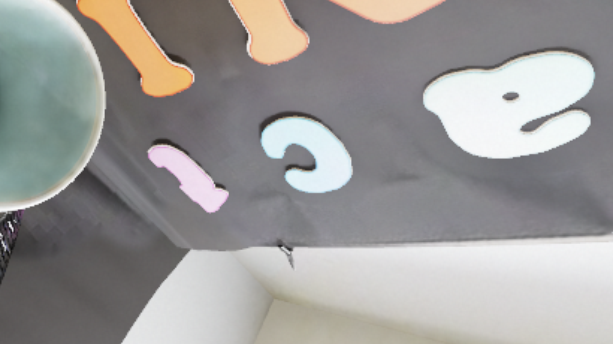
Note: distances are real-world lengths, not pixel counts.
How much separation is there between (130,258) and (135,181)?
0.352 meters

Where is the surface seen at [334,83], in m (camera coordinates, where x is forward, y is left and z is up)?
(0.856, -0.043, 0.167)

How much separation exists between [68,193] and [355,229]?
2.977 ft

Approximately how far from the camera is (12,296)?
1.277 m

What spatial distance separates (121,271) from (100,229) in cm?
18.0

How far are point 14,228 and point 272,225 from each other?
1193mm

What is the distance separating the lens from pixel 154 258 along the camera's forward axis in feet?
5.384

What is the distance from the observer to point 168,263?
5.530 ft

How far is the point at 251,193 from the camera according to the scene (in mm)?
1241

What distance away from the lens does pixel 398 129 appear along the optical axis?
0.907 meters

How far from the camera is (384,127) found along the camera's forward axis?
913mm

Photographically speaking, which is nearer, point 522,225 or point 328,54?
point 328,54

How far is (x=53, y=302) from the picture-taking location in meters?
1.374

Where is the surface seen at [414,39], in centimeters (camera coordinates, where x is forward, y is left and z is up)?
(75.2, -16.2, 21.2)

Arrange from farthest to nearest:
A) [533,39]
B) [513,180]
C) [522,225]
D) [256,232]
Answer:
[256,232]
[522,225]
[513,180]
[533,39]

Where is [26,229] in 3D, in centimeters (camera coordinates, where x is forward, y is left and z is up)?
(128.6, 88.2, -19.0)

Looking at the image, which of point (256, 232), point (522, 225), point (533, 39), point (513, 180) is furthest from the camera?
point (256, 232)

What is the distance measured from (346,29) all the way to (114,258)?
120.0cm

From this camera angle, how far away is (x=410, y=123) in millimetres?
889

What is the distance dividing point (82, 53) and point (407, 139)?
812 millimetres

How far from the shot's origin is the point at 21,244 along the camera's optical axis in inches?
50.43

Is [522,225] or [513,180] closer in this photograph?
[513,180]
